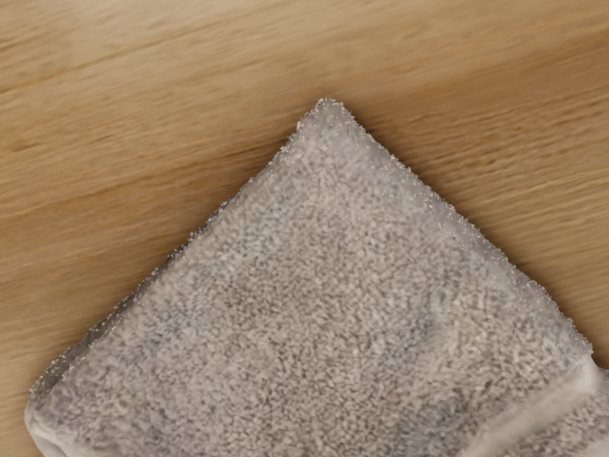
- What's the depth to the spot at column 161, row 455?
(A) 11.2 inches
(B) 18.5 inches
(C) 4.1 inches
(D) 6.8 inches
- A
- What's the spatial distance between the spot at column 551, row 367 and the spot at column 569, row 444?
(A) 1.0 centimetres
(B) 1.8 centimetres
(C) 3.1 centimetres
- C
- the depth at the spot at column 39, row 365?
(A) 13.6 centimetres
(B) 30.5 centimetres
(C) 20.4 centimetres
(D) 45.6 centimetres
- B
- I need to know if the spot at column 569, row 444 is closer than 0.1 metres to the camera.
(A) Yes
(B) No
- B
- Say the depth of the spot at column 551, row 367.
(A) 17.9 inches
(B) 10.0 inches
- B
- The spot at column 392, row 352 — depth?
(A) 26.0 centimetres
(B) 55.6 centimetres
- A
